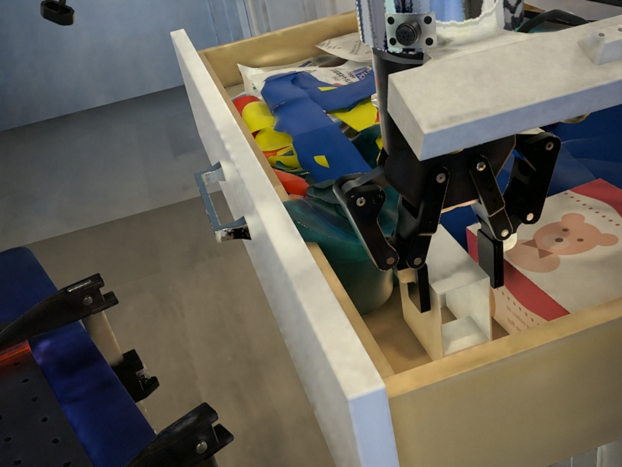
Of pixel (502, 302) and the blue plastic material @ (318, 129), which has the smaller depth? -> pixel (502, 302)
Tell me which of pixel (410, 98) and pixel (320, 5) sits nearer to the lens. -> pixel (410, 98)
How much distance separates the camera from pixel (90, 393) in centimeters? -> 51.5
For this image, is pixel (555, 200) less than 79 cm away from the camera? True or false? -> True.
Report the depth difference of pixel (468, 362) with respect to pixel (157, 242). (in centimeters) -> -183.7
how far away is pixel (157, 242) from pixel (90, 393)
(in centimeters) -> 173.5
